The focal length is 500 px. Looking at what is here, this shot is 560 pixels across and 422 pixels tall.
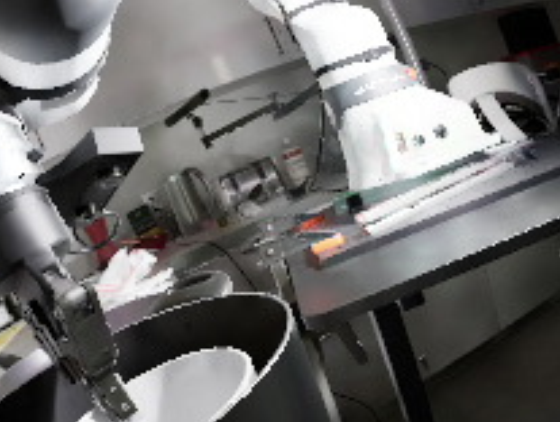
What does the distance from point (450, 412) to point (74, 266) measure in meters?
1.61

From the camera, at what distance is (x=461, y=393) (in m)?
1.75

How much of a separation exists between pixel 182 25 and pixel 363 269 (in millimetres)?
1607

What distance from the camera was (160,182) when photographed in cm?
208.8

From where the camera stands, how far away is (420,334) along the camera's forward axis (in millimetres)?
1787

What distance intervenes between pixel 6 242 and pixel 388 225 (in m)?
0.42

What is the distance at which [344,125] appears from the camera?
2.135 ft

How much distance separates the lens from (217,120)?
2164 mm

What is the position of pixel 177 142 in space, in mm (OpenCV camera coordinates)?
(-436, -303, 2109)

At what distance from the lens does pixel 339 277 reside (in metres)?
0.50

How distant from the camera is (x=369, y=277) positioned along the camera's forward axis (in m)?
0.46

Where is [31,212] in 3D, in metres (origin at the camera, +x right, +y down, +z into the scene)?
(-0.159, -0.004, 0.293)

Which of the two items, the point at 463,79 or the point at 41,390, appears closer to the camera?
the point at 41,390

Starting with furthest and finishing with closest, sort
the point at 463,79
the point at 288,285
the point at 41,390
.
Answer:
the point at 463,79 → the point at 288,285 → the point at 41,390

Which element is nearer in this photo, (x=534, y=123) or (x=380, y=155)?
(x=380, y=155)

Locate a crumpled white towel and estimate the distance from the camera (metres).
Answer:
(112, 279), 1.082 metres

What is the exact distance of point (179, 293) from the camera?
0.40 metres

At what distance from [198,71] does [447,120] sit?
1.39 metres
